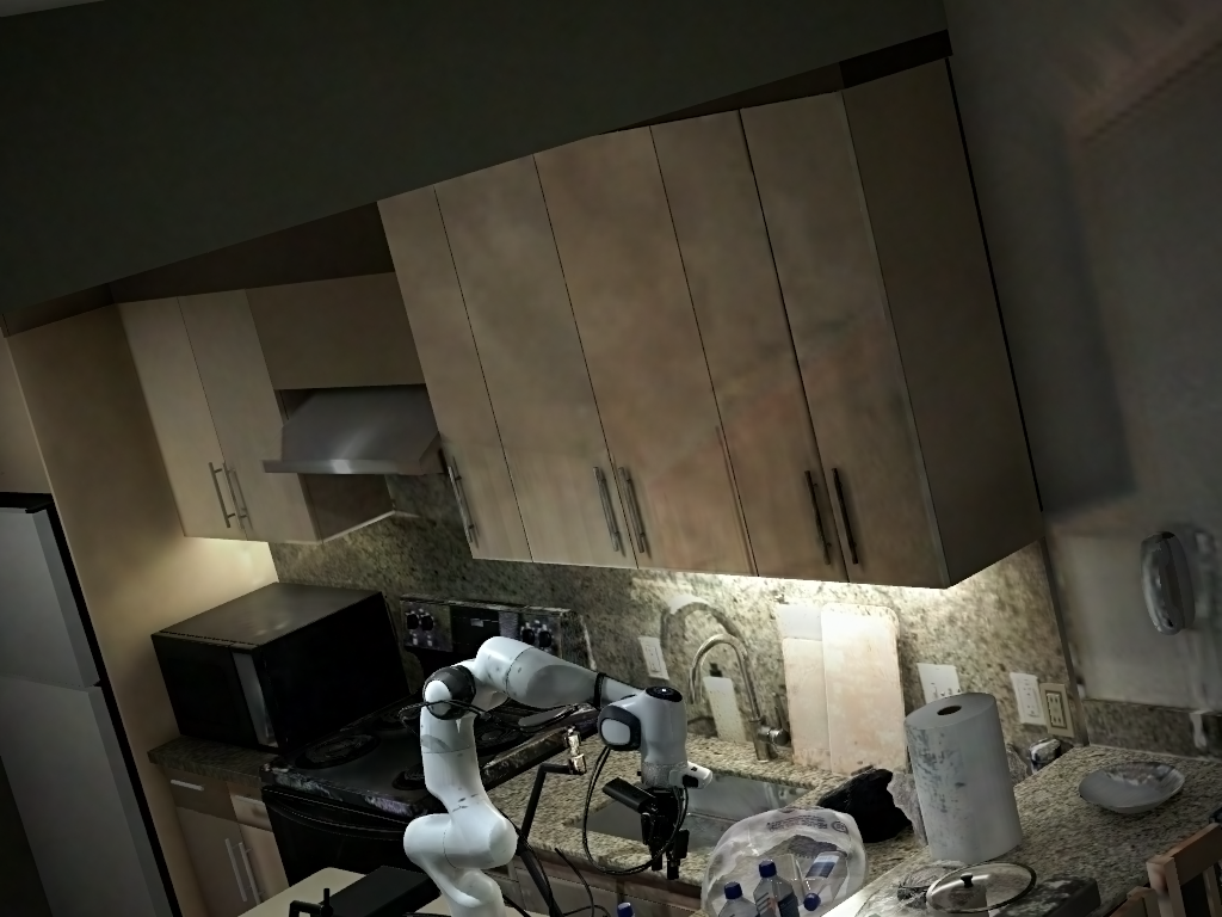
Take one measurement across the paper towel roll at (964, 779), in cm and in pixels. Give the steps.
Physical span ≈ 18.1 cm
Edge pixels: (916, 789), (1009, 770)
Span in the image = sqrt((1009 - 916)^2 + (789 - 770)^2) = 95 px
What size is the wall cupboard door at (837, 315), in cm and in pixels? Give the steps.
Physical span ≈ 99.0 cm
Edge pixels: (790, 99), (898, 586)
Span in the image = sqrt((898 - 790)^2 + (586 - 99)^2) = 499 px
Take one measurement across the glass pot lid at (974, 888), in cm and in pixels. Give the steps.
Physical span ≈ 20.0 cm
Edge pixels: (926, 898), (1036, 876)
Span in the image = sqrt((1036 - 926)^2 + (898 - 876)^2) = 112 px
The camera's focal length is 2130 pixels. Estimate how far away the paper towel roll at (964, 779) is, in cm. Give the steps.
Distance = focal length * physical span / span in the image = 2130 * 18.1 / 95 = 405.8 cm
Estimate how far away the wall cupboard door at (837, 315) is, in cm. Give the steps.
Distance = focal length * physical span / span in the image = 2130 * 99.0 / 499 = 422.6 cm
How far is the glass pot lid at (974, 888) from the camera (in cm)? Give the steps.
Distance = focal length * physical span / span in the image = 2130 * 20.0 / 112 = 380.4 cm
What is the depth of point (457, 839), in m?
4.280
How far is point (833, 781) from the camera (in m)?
4.931
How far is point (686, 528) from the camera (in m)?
4.719
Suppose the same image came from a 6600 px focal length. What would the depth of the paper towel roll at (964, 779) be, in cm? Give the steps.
Distance = focal length * physical span / span in the image = 6600 * 18.1 / 95 = 1257.5 cm
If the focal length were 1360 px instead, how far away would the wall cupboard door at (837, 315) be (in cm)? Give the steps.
Distance = focal length * physical span / span in the image = 1360 * 99.0 / 499 = 269.8 cm
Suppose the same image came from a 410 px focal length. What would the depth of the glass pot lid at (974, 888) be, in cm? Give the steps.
Distance = focal length * physical span / span in the image = 410 * 20.0 / 112 = 73.2 cm
